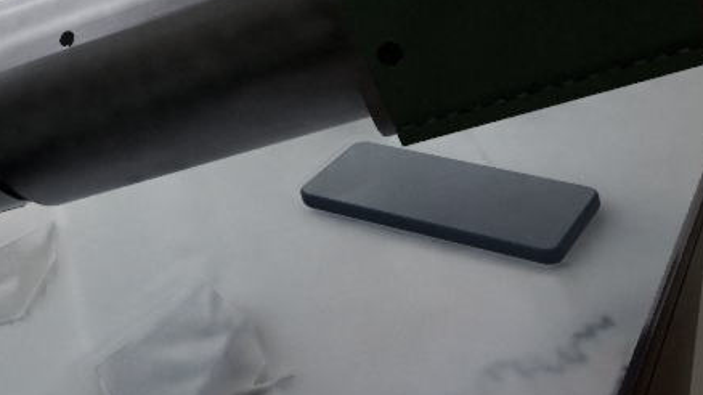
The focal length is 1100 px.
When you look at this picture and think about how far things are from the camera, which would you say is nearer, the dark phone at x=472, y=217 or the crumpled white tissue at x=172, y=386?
the crumpled white tissue

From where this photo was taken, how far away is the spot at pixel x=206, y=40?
around 11 inches

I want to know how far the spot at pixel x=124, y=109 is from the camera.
around 12 inches

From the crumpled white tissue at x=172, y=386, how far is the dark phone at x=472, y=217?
around 9 inches

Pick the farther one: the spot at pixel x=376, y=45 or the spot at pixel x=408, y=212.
the spot at pixel x=408, y=212

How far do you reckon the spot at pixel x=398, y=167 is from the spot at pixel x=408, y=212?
around 2 inches

